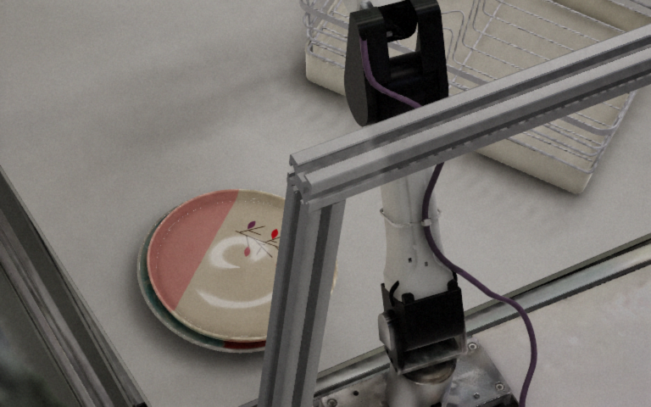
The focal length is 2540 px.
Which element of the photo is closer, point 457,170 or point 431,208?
point 431,208

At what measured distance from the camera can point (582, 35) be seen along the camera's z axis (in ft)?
10.152

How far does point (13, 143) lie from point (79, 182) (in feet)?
0.315

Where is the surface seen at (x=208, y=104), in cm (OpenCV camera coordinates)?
(-14.0, -11.8, 304.7)

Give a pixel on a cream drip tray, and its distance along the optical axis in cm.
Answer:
[530,160], 300.2 cm

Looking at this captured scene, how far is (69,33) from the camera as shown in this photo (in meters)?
3.095

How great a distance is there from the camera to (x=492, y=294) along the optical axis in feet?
8.891

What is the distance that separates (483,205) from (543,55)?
9.63 inches

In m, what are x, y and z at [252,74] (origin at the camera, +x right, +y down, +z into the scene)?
(-0.089, -0.157, 3.083)

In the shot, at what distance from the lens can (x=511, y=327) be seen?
287.9 centimetres

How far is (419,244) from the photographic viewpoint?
2.653 metres

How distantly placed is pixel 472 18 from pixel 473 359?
51.5cm

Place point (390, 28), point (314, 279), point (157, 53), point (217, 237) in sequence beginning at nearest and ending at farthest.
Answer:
point (314, 279) → point (390, 28) → point (217, 237) → point (157, 53)

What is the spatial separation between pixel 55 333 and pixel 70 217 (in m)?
0.137

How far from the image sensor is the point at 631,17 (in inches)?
123.82

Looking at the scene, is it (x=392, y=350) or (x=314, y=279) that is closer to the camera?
(x=314, y=279)

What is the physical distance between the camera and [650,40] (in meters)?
1.768

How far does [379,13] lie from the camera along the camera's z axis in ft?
8.368
